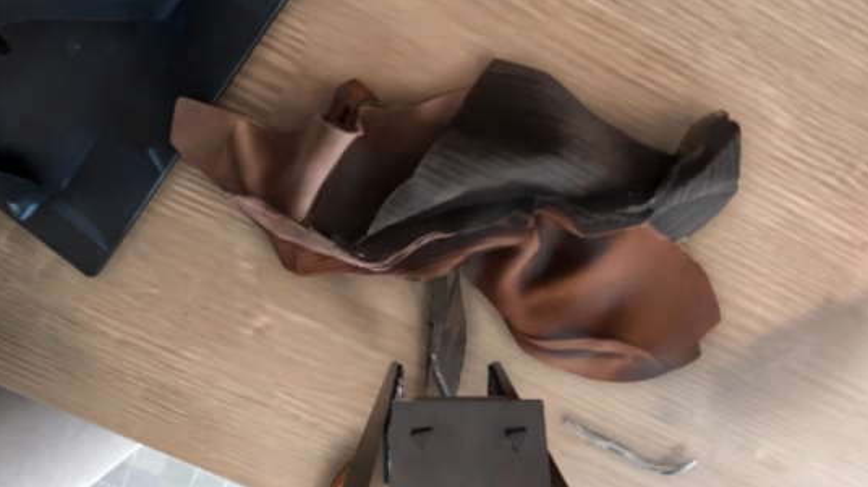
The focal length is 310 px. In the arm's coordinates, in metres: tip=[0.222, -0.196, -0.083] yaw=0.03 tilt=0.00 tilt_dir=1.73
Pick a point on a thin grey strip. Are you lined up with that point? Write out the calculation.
Thin grey strip: pixel (590, 437)
Where the gripper would land: (444, 374)
Gap right in the picture ≈ 0.086 m
Gap up in the picture ≈ -0.043 m
Picture right, in the arm's axes = (cos(yaw), sin(yaw)) = (cos(0.03), sin(0.03)) = (1.000, 0.030)
Picture up, in the arm's axes = (-sin(yaw), cos(yaw)) = (-0.030, 1.000)
Move = gap right * picture right + gap up * picture up = 0.086 * (1.000, 0.030) + (-0.043) * (-0.030, 1.000) = (0.087, -0.040) m
Target = tip + move = (0.222, -0.196) + (0.087, -0.040) = (0.309, -0.236) m
Length of the move = sqrt(0.087^2 + (-0.040)^2) = 0.096 m
Lined up (within 0.02 m)? 0.096 >= 0.02, so no
